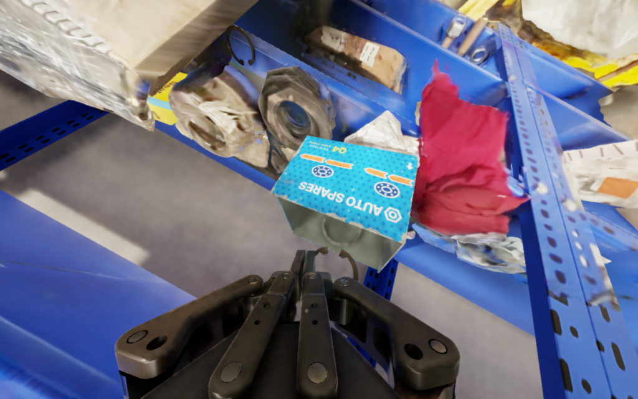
For this image, is the camera closer to the wrapped brown rings seen at (238, 131) or not, when compared with the red cloth seen at (467, 172)? Return a boolean. false
What's the distance from my viewpoint to the blue cardboard box seen at (361, 192)? In inches, please. A rough figure will do. ~8 in
What depth does the camera see the spot at (73, 126) at? In inches, please. A rough figure will do. ~21 in
What's the depth to the dark circlip seen at (230, 28)? In inches, please. A rough figure will do. ~10 in
How much distance separates the camera from the spot at (591, 63)? In inches, please. A rough figure will do. ~23 in
